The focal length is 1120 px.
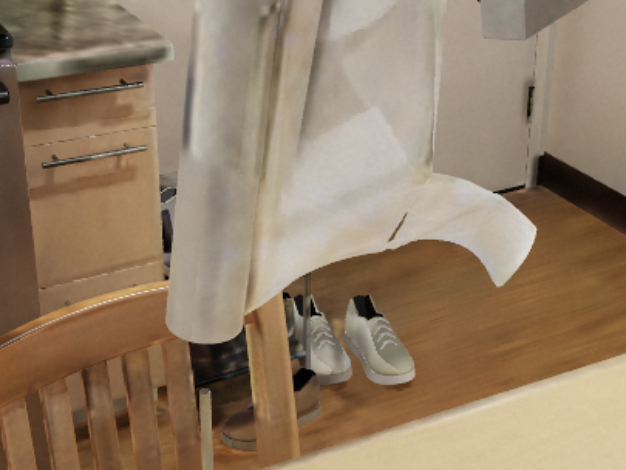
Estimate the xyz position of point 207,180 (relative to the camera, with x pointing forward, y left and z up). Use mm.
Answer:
(616, 57, 30)

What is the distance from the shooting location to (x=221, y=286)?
2.130 feet

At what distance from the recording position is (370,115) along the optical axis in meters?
0.666

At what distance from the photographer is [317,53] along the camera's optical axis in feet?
2.088

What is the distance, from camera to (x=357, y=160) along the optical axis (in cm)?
67.8

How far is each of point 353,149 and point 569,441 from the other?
0.556 meters

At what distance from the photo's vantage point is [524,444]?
3.625ft

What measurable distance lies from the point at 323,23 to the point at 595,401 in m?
0.679

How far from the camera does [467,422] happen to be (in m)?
1.137

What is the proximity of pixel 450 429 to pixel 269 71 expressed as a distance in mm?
622

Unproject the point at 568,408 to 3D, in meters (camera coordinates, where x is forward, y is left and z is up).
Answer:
(1.156, -0.266, -0.181)

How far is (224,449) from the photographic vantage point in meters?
2.344

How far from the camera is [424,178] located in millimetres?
708
